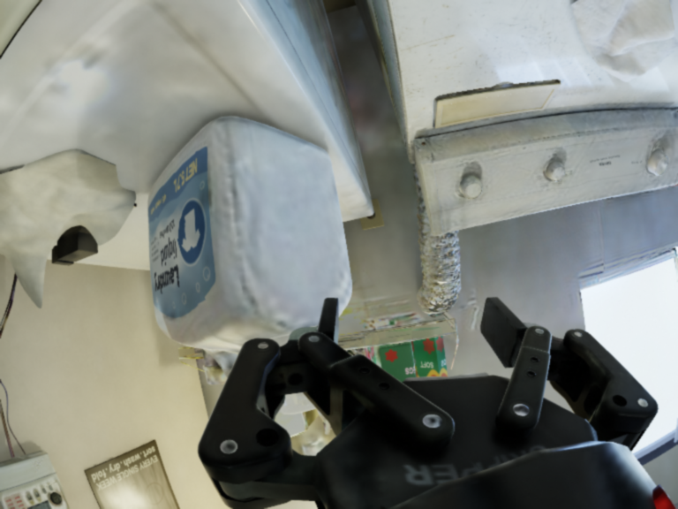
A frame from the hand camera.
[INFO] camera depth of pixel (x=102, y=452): 54.9 cm
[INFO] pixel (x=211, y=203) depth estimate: 22.3 cm
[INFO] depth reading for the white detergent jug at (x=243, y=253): 21.8 cm
